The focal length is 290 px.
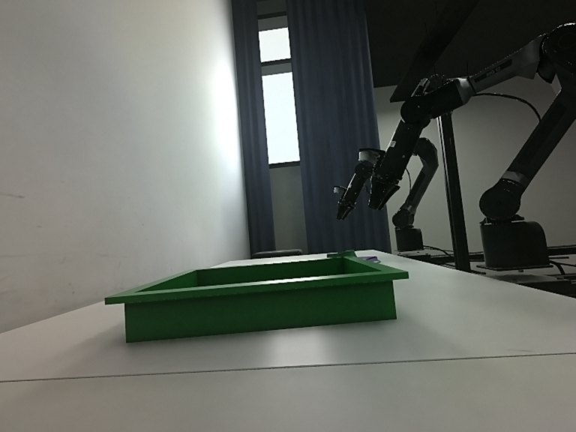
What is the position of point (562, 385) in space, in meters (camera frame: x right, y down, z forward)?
(0.173, 0.107, 0.185)

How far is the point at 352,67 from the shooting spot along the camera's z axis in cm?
218.9

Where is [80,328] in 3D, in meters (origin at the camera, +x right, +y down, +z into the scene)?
(-0.301, 0.164, 0.426)

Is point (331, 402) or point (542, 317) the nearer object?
point (331, 402)

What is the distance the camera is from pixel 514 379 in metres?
0.198

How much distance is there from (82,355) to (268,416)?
0.249 metres

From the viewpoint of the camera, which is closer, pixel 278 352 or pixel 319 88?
pixel 278 352

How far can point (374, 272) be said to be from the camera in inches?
13.75

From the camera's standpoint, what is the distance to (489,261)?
56.6 centimetres

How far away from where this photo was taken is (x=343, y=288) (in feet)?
1.137

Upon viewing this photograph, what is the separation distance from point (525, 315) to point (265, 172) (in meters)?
1.975

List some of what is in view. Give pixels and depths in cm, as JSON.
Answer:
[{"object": "tub", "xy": [173, 313], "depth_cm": 34.3}]

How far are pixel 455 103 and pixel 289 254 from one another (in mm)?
1355

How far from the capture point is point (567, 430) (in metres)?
0.147

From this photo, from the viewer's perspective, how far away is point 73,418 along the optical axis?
0.196m

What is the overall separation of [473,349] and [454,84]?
55.3 centimetres

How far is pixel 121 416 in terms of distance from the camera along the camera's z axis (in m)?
0.193

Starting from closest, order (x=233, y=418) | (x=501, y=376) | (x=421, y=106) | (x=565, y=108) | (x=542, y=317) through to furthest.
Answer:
(x=233, y=418) < (x=501, y=376) < (x=542, y=317) < (x=565, y=108) < (x=421, y=106)
